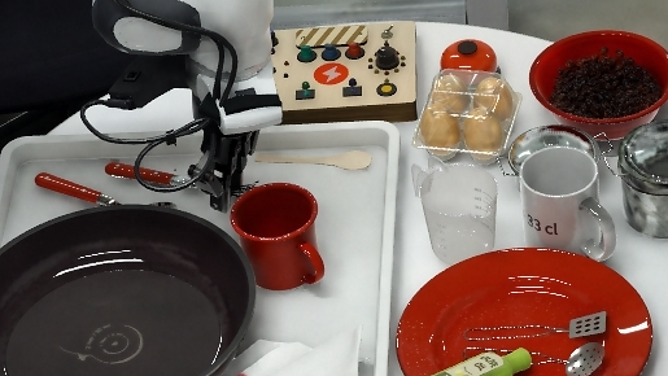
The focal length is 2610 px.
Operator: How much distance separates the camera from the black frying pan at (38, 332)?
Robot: About 2.72 meters.
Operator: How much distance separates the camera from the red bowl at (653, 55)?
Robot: About 2.90 meters.
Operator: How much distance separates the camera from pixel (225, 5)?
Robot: About 2.55 meters.
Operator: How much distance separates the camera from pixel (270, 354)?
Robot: About 2.64 meters.
